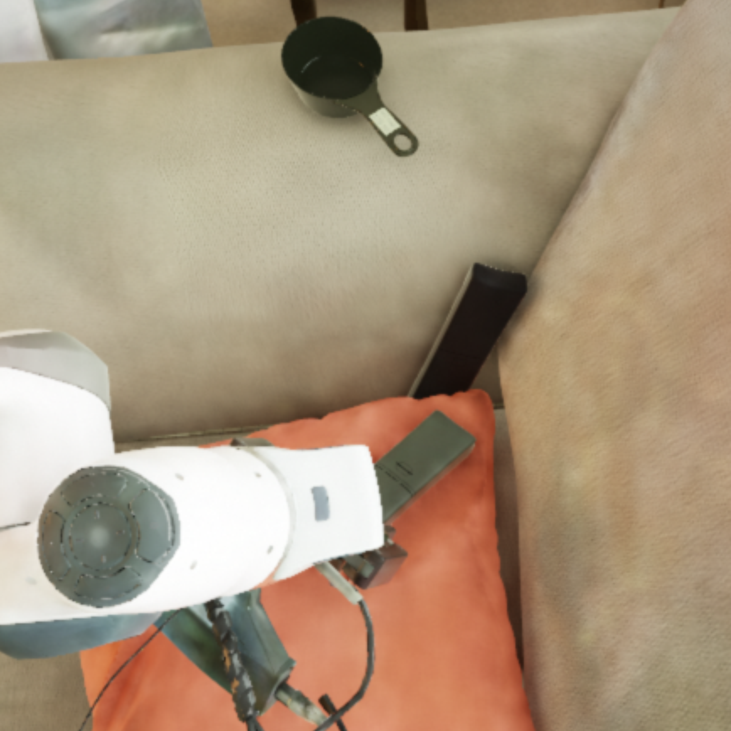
Q1. Camera distance of the black measuring cup at (341, 85)? [metres]
A1. The z-distance from the camera to the black measuring cup at (341, 85) is 0.966 meters.

Q2. How far is it from the spot at (696, 347) over to the remote control at (442, 450)? [metres]
A2. A string stretched from the spot at (696, 347) to the remote control at (442, 450) would measure 0.261 meters.

Q3. Which one is deeper in the image, the black remote at (494, 309) or the spot at (187, 42)?
A3. Between the spot at (187, 42) and the black remote at (494, 309), the greater distance from the camera belongs to the spot at (187, 42).

Q4. Find which of the spot at (603, 607) and the remote control at (442, 450) lies farther from the camera.
A4. In terms of distance to the camera, between the spot at (603, 607) and the remote control at (442, 450) the larger belongs to the remote control at (442, 450).

Q5. Determine whether the spot at (696, 347) is positioned farther from the camera than the spot at (76, 298). Answer yes or no.
A5. No

